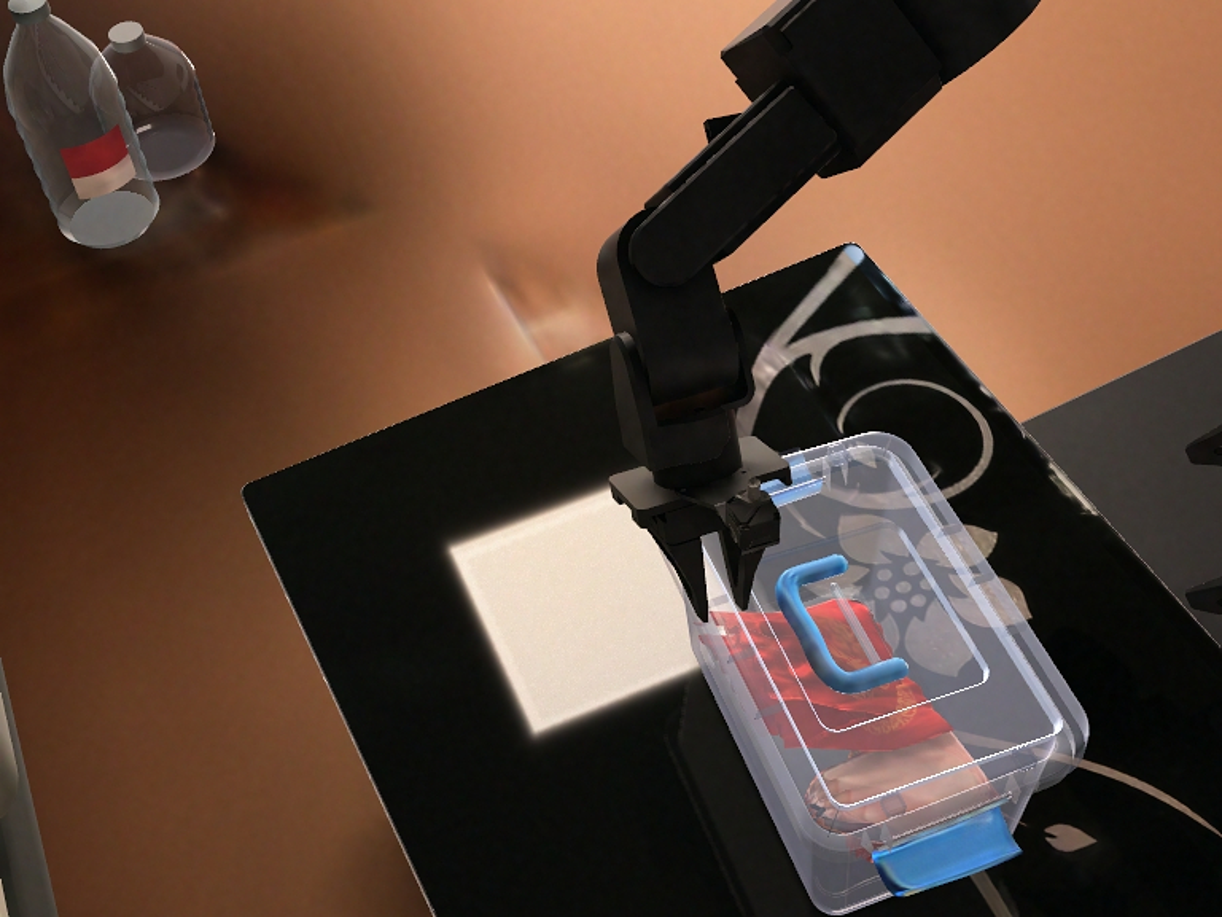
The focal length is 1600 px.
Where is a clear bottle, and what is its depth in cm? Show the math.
Pixel: (110, 166)
Edge pixels: (22, 138), (124, 101)
Size in the image = sqrt((124 - 22)^2 + (138 - 101)^2) = 109 px
True size: about 13.5 cm
Distance from the camera = focal length * true size / size in the image = 1600 * 13.5 / 109 = 198.2 cm
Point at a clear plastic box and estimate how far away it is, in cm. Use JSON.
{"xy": [933, 854], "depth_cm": 98.6}
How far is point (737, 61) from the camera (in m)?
1.003
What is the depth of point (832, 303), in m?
1.428
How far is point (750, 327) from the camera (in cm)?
141.4
